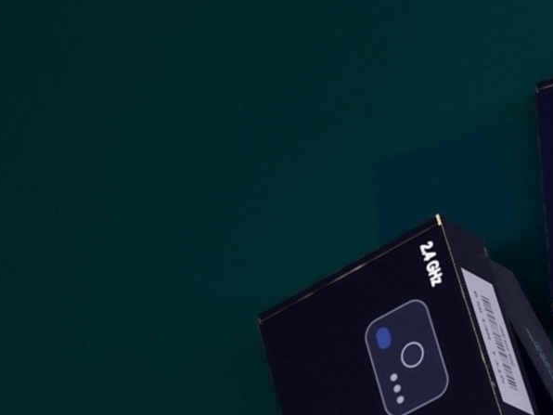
### Estimate the camera's range to pixel column 276, row 77. A rough figure will do.
116 centimetres

### Quick one: depth of pixel column 338, row 293? A rough figure will do.
96 centimetres

### Pixel column 353, row 88 — depth? A rough figure will do.
113 centimetres

### camera to pixel column 33, row 31 distance pls
A rough figure will do.
126 centimetres

### What distance separates pixel column 117, row 74 from the camera? A rough figure will do.
122 centimetres

### Say the depth of pixel column 7, row 33. A rough figure will do.
127 centimetres

